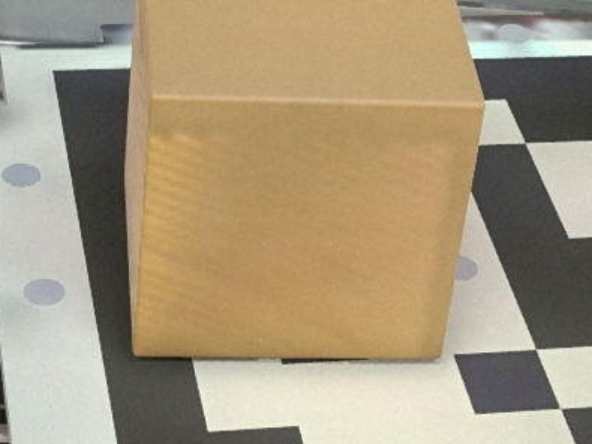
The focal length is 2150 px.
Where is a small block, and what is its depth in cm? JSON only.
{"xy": [290, 50], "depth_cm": 38.1}
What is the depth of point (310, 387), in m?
0.400
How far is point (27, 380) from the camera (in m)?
0.395
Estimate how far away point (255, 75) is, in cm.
37.4
